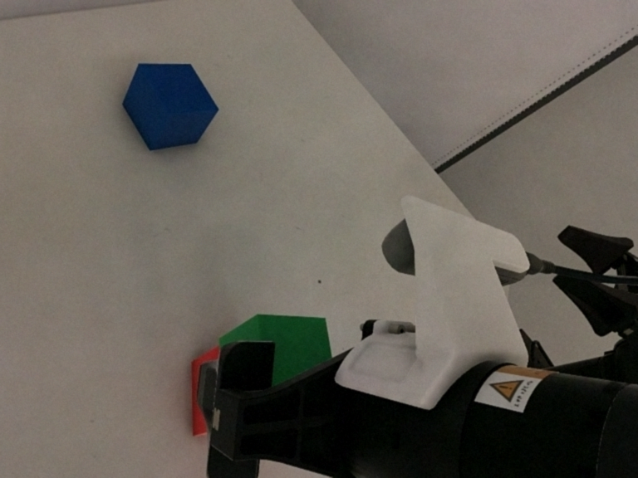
(1) what is the distance from camera to the spot at column 505, row 165 minus the distance to the spot at column 108, row 38
Use cm. Tell me briefly.
Solution: Roughly 47.4 centimeters.
(2) For this image, determine the depth of the blue cube seen at column 175, row 106. Use cm. Tell me briefly.
Solution: It's 32.8 centimeters away.
(3) From the camera, how far is the spot at column 179, row 383 (cm)? Tell me briefly.
Solution: It's about 28.3 centimeters away.
(4) Say the depth of the spot at column 516, row 276. Use cm. Tell me briefly.
Solution: Around 20.3 centimeters.
(5) Distance of the spot at column 108, row 377 from the lens (cm)? Tell me briefly.
Solution: I'd say 25.9 centimeters.
(6) Which is closer: the spot at column 290, row 451, the spot at column 63, row 447? Tell me briefly.
Solution: That's the spot at column 290, row 451.
(7) I'd like to know the distance between the spot at column 290, row 451 and the blue cube seen at column 175, row 106. Use cm. Tell me briefly.
Solution: Approximately 27.7 centimeters.
